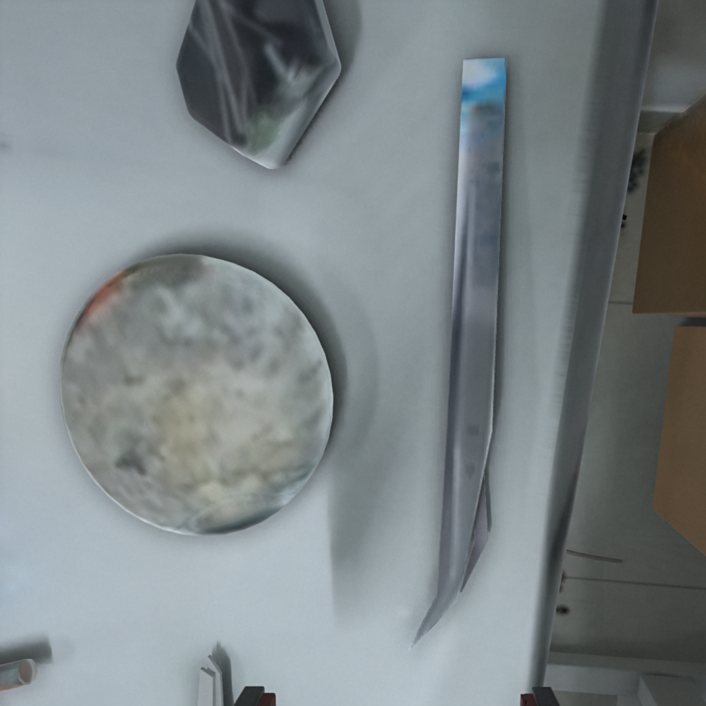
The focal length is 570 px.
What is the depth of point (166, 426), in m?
0.153
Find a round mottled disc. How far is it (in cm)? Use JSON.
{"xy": [221, 348], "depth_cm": 14.9}
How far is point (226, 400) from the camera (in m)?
0.151
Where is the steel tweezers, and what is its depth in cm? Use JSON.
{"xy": [486, 154], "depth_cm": 14.9}
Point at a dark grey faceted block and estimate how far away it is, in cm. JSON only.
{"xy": [250, 106], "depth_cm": 13.5}
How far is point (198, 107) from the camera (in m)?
0.137
